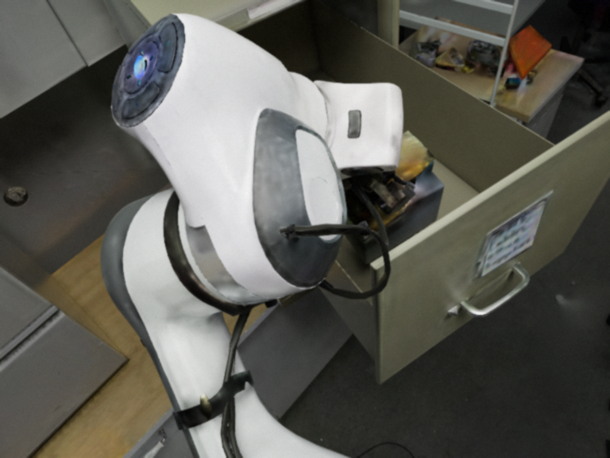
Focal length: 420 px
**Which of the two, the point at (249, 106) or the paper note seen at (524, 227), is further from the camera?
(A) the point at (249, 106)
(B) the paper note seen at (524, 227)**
(B) the paper note seen at (524, 227)

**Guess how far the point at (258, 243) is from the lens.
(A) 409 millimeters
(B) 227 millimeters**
(B) 227 millimeters

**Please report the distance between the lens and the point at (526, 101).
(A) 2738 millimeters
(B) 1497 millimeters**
(B) 1497 millimeters

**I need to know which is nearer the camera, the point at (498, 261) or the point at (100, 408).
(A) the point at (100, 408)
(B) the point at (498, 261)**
(B) the point at (498, 261)

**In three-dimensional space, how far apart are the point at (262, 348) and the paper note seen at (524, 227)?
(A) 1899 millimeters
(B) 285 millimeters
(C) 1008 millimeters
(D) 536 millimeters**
(C) 1008 millimeters

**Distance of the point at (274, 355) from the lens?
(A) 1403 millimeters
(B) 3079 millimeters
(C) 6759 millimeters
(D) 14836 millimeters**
(A) 1403 millimeters

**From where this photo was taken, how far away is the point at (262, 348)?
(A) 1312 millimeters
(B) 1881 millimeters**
(A) 1312 millimeters

